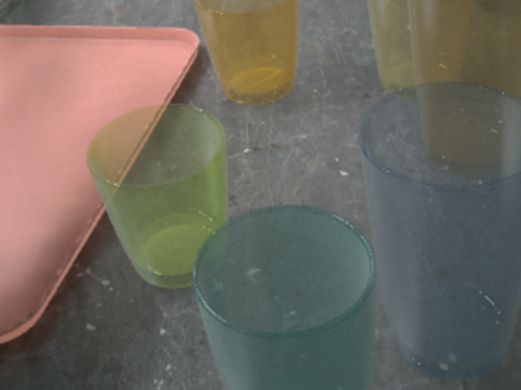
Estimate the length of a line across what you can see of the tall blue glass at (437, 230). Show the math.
Physical span ~ 15.1 cm
Endpoints: (412, 366), (465, 82)
Apparent span = sqrt((465 - 412)**2 + (366 - 82)**2) = 289 px
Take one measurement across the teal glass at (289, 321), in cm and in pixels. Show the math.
Physical span ~ 7.3 cm
Endpoints: (203, 321), (375, 321)
Apparent span = 375 - 203 = 172 px
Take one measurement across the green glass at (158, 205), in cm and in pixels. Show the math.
Physical span ~ 11.5 cm
Endpoints: (155, 105), (162, 287)
Apparent span = sqrt((162 - 155)**2 + (287 - 105)**2) = 182 px
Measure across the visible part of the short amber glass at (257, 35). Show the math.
Physical span ~ 7.5 cm
Endpoints: (203, 35), (298, 35)
Apparent span = 298 - 203 = 95 px
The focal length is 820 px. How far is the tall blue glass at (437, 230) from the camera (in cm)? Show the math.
Depth = focal length * physical span / apparent span = 820 * 15.1 / 289 = 42.8 cm
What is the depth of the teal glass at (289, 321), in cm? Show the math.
Depth = focal length * physical span / apparent span = 820 * 7.3 / 172 = 34.8 cm
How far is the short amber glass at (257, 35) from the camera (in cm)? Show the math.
Depth = focal length * physical span / apparent span = 820 * 7.5 / 95 = 64.7 cm
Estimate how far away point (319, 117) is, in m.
0.646
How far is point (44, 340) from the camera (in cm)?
49.6
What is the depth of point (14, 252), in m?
0.562
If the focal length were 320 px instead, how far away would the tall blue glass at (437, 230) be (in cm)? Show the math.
Depth = focal length * physical span / apparent span = 320 * 15.1 / 289 = 16.7 cm
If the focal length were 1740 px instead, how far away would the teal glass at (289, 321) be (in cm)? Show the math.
Depth = focal length * physical span / apparent span = 1740 * 7.3 / 172 = 73.8 cm
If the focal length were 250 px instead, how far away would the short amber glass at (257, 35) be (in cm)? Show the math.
Depth = focal length * physical span / apparent span = 250 * 7.5 / 95 = 19.7 cm
